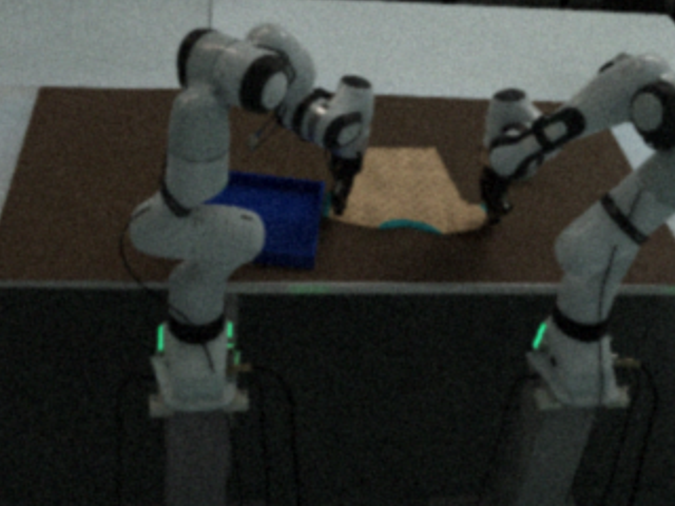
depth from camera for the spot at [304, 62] about 1.79 metres
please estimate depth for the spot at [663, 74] about 1.75 metres
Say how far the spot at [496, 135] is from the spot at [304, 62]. about 0.52 metres
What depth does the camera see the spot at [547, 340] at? about 2.10 metres
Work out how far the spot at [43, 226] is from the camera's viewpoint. about 2.19 metres
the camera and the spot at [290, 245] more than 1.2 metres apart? yes
